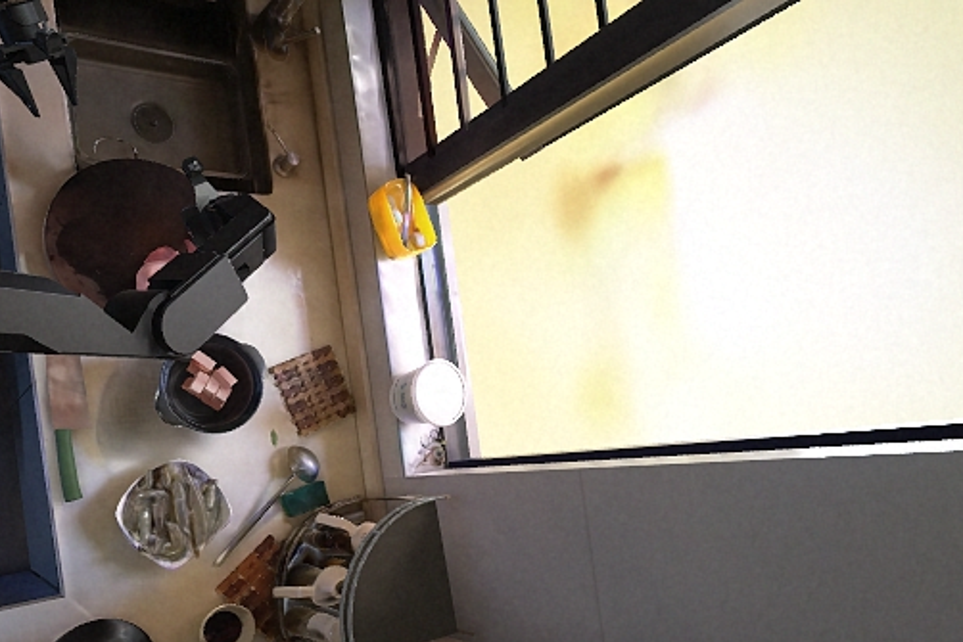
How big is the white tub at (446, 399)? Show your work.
Physical size ≈ 15.1 cm
Edges: (389, 392), (465, 392)
Size in pixels = 465 − 389 = 76 px
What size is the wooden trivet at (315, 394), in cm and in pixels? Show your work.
Physical size ≈ 15.4 cm
Edges: (299, 356), (328, 425)
Size in pixels = √((328 − 299)² + (425 − 356)²) = 75 px
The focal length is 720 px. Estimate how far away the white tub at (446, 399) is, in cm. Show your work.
Depth = focal length × physical size ÷ size in pixels = 720 × 15.1 ÷ 76 = 143.1 cm
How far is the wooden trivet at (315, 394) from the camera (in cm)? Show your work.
Depth = focal length × physical size ÷ size in pixels = 720 × 15.4 ÷ 75 = 147.8 cm
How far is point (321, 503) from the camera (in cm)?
147.4
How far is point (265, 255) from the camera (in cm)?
118.5
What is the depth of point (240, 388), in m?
1.40
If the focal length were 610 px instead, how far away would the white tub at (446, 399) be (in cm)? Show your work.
Depth = focal length × physical size ÷ size in pixels = 610 × 15.1 ÷ 76 = 121.2 cm
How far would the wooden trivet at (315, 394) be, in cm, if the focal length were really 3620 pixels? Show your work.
Depth = focal length × physical size ÷ size in pixels = 3620 × 15.4 ÷ 75 = 743.3 cm
